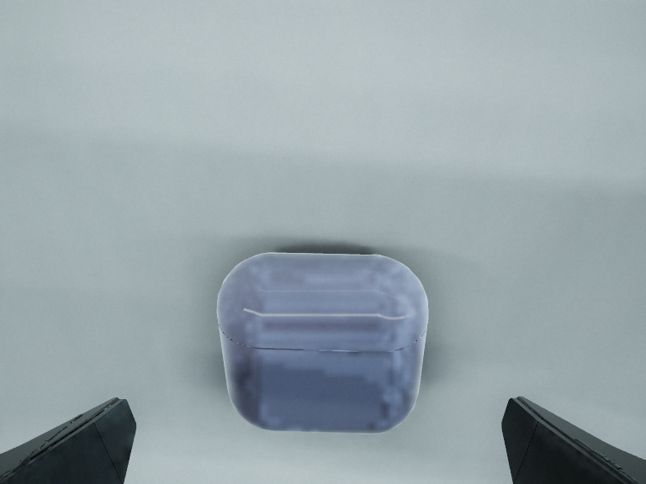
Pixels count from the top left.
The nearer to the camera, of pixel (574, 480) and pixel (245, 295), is pixel (574, 480).
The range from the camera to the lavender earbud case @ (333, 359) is 130 mm.
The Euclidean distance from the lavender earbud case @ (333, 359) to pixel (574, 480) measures 49 mm.
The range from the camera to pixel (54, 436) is 112 mm.
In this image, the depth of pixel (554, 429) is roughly 116 mm.
